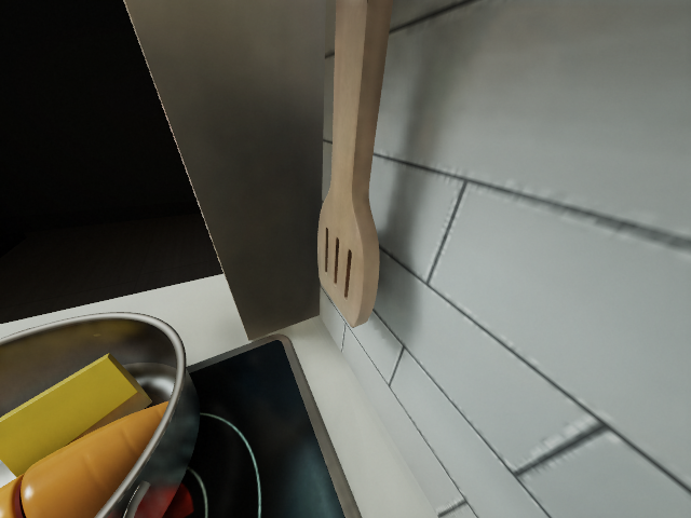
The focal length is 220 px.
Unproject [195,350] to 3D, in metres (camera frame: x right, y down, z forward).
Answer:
(-0.119, 0.072, 0.171)

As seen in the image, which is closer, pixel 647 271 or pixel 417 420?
pixel 647 271

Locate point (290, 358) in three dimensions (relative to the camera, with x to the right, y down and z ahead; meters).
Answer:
(-0.042, 0.077, 0.167)

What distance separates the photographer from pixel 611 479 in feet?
0.150

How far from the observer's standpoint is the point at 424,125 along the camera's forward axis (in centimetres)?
6.7

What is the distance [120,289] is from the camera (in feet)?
3.200

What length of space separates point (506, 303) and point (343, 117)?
68mm

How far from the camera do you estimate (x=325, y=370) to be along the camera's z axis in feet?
0.537

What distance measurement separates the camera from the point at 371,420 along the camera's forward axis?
13.9cm

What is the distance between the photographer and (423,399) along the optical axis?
9.6cm

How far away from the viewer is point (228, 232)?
0.128m

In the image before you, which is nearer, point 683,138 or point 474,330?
point 683,138

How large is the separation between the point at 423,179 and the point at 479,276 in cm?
3.5

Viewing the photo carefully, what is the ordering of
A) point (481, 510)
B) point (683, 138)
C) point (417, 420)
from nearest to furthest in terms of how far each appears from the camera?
point (683, 138) → point (481, 510) → point (417, 420)

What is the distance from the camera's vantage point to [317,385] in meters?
0.154

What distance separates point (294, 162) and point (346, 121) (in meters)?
0.073

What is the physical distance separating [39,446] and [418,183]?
0.191 metres
